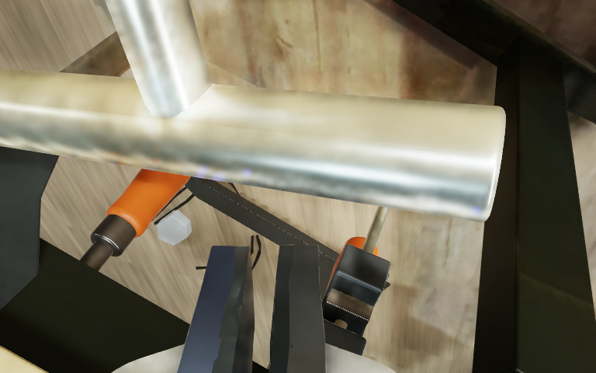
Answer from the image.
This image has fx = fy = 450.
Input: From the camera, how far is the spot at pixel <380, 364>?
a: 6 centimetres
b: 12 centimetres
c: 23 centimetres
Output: a
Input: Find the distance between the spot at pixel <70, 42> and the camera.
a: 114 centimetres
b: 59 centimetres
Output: a
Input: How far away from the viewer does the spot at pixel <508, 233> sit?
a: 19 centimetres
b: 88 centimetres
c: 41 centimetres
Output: c
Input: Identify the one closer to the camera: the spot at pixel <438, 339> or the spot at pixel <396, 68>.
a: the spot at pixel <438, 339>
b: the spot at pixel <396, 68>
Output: b
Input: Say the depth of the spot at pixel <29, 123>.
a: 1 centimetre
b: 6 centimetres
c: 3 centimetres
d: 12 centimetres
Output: b
